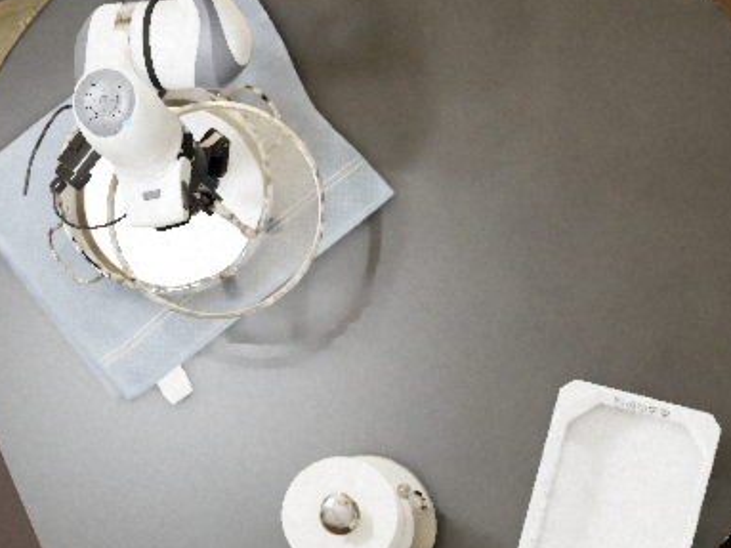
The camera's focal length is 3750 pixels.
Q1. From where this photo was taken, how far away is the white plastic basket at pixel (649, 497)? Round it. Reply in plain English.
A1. The white plastic basket at pixel (649, 497) has a depth from the camera of 4.4 m.

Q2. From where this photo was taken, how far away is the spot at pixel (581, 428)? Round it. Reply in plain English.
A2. The spot at pixel (581, 428) has a depth from the camera of 4.4 m.

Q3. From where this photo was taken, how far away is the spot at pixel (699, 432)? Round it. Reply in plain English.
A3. The spot at pixel (699, 432) has a depth from the camera of 4.3 m.

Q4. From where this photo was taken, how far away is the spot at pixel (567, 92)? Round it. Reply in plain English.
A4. The spot at pixel (567, 92) has a depth from the camera of 4.5 m.

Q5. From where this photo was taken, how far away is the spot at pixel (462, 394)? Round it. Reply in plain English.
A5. The spot at pixel (462, 394) has a depth from the camera of 4.5 m.

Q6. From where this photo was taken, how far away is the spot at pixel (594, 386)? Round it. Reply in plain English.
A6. The spot at pixel (594, 386) has a depth from the camera of 4.3 m.

